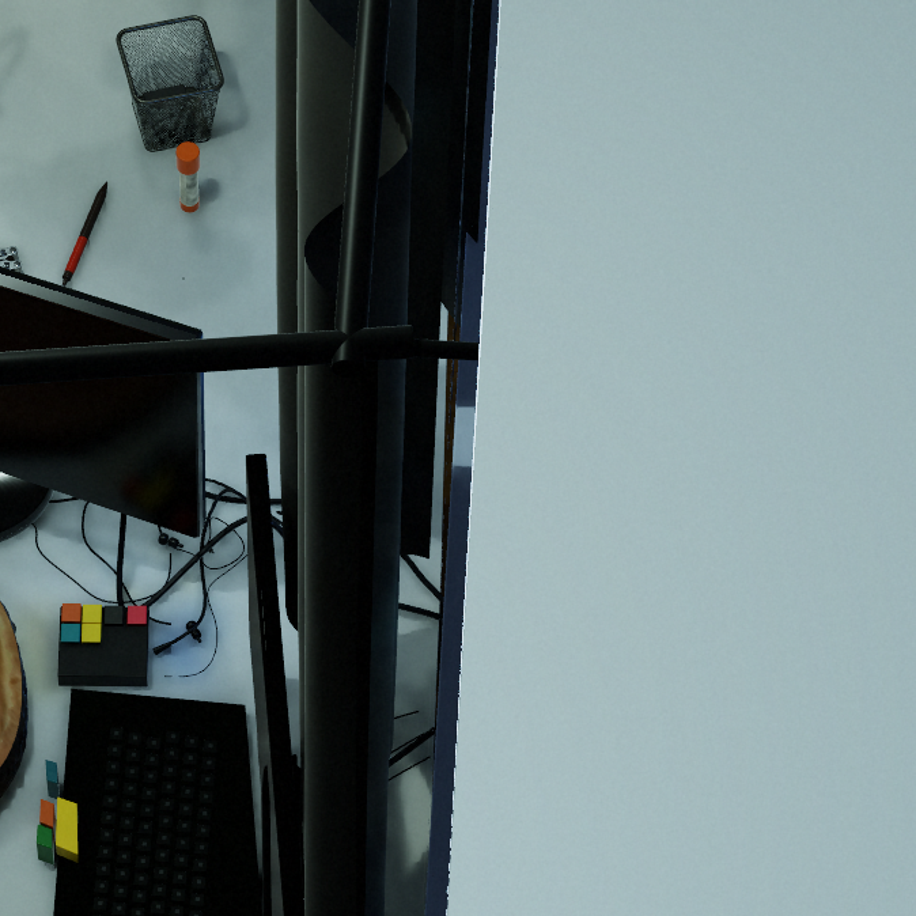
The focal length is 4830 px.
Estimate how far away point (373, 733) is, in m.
3.952
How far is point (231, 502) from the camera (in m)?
4.862
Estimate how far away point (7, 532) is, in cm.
483.2
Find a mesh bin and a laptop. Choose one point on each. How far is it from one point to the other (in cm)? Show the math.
Mesh bin: at (177, 118), depth ≈ 506.3 cm
Laptop: at (135, 771), depth ≈ 469.7 cm
Offset across the image ≈ 67.8 cm
Depth offset = 506.3 − 469.7 = 36.6 cm
Distance = √(offset across the image² + depth offset²) = √(67.8² + 36.6²) = 77.0 cm
